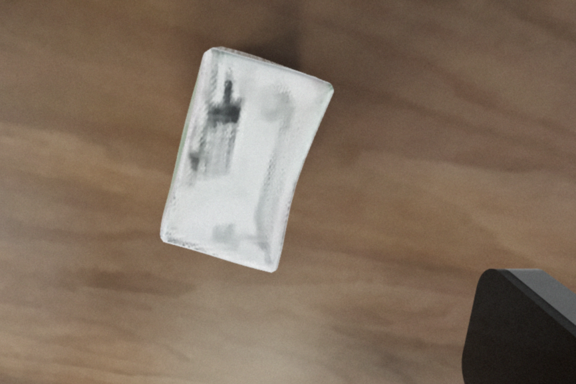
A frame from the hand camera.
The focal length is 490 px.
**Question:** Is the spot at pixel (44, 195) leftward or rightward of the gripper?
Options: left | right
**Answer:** left

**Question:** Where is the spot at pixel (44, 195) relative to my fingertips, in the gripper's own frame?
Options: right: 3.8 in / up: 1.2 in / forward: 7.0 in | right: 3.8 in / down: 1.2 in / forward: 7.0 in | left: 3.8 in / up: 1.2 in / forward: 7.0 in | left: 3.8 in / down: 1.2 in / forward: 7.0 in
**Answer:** left: 3.8 in / down: 1.2 in / forward: 7.0 in

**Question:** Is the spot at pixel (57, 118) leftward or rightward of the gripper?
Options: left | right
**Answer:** left

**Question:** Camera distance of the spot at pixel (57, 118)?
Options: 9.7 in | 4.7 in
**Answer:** 9.7 in

